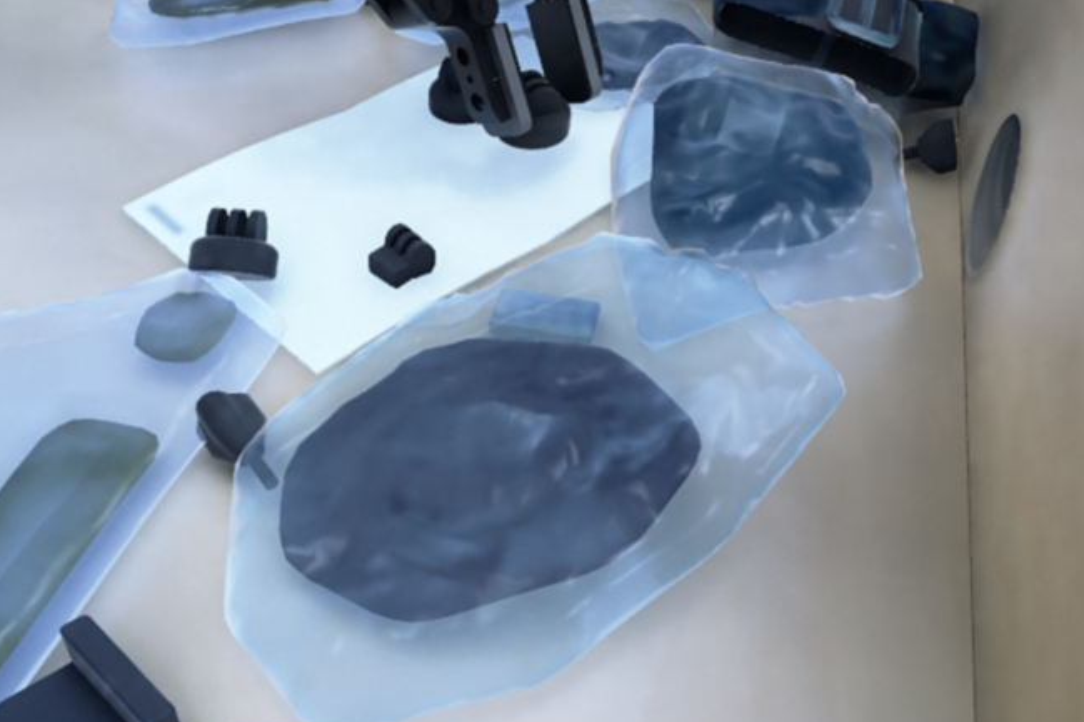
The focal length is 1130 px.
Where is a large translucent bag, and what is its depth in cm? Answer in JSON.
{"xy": [417, 489], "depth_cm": 28.6}
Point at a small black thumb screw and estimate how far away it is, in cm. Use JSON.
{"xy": [224, 424], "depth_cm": 30.5}
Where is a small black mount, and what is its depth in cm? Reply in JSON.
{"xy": [391, 257], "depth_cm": 37.1}
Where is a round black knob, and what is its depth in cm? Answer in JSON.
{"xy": [220, 244], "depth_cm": 34.7}
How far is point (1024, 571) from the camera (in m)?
0.26
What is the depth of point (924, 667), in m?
0.28
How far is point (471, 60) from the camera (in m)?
0.38
